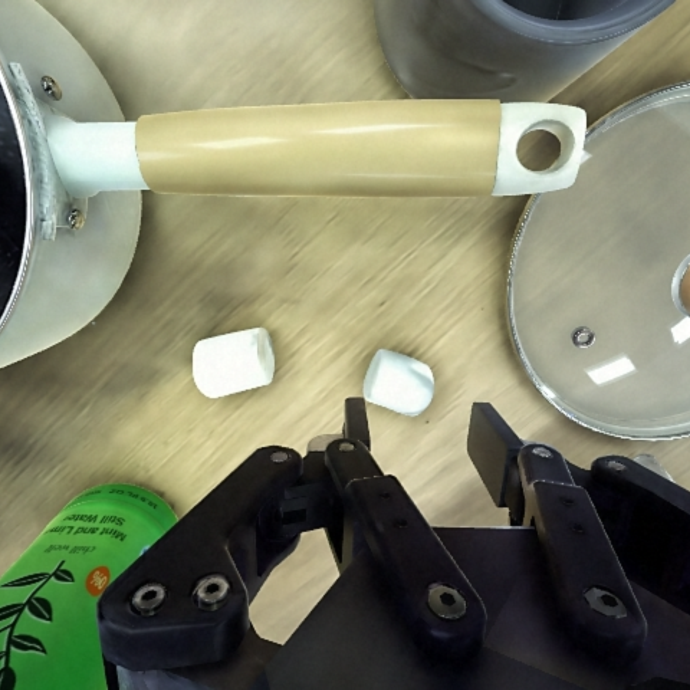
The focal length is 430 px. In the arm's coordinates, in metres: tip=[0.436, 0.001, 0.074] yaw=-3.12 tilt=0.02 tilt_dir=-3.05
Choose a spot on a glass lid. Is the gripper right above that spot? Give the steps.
Glass lid: at (624, 286)
Where the gripper would land: (402, 388)
Offset right in the picture ≈ 0.095 m
Offset up in the picture ≈ 0.052 m
Picture right, in the arm's axes = (cos(yaw), sin(yaw)) = (cos(-3.12), sin(-3.12)) = (-1.000, -0.022)
Picture up, in the arm's axes = (-sin(yaw), cos(yaw)) = (0.022, -1.000)
Move = offset right × picture right + offset up × picture up = 0.095 × (-1.000, -0.022) + 0.052 × (0.022, -1.000) = (-0.094, -0.054) m
Goal = tip + move = (0.436, 0.001) + (-0.094, -0.054) = (0.342, -0.053) m
Distance to move = √((-0.094)² + (-0.054)²) = 0.108 m
Lined up (within 0.02 m)? 0.108 ≥ 0.02, so no
